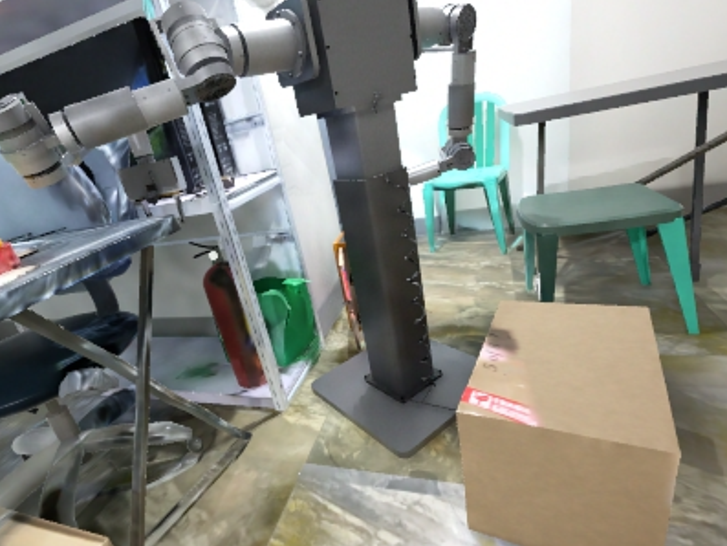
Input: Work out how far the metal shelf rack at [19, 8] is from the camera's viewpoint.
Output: Roughly 1.208 m from the viewpoint.
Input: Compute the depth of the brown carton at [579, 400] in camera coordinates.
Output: 0.795 m.
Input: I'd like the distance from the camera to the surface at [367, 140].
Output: Roughly 1.057 m.
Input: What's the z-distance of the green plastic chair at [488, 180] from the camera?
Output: That's 2.199 m.
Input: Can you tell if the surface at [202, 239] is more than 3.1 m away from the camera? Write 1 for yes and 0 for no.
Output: 0
